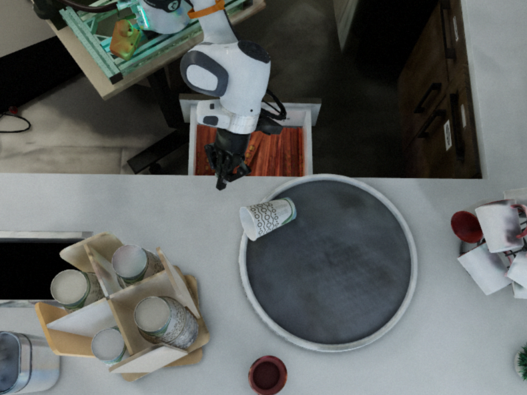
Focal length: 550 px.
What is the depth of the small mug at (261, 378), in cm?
120.4
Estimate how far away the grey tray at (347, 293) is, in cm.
141.6
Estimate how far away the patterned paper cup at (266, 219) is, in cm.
139.0
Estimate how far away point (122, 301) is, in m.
0.954
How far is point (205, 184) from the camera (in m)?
1.441
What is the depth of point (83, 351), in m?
1.006
